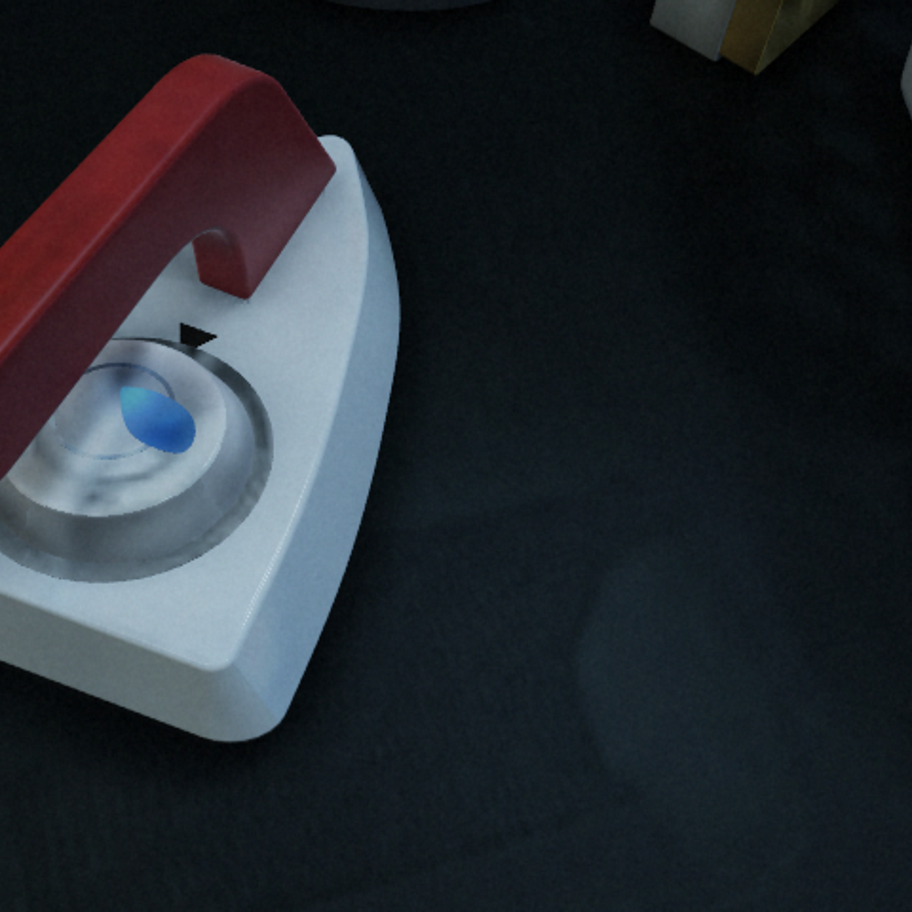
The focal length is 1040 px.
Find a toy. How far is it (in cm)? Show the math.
Pixel: (107, 358)
Opposite edges: (64, 689), (269, 76)
Span in the image = √((269 − 64)² + (689 − 76)²) = 646 px
Physical span ≈ 10.0 cm
Depth = focal length × physical span / span in the image = 1040 × 10.0 / 646 = 16.1 cm
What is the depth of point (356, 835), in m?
0.167
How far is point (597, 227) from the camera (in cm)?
25.3
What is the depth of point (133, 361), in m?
0.168
